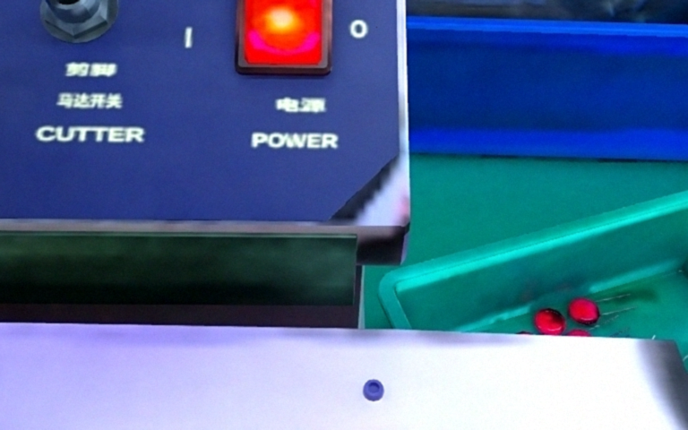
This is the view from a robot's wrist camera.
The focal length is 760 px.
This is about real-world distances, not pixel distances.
Tell me how far it is between the point at [79, 296] and the point at [544, 347].
113 millimeters

Distance from camera: which is greater, the point at [79, 296] or the point at [462, 114]?
The point at [462, 114]

how far behind the point at [343, 141], depth-wise, is the point at [485, 238]?
349 millimeters

Camera distance of the point at [573, 216]?
543 millimeters

Where along the depth axis is the point at [282, 417], counting from the camera?
150 millimeters

From the camera, how far is the point at [544, 347]?
163 millimeters

How far does the point at [343, 141] sit from the point at [462, 114]?
383 millimeters

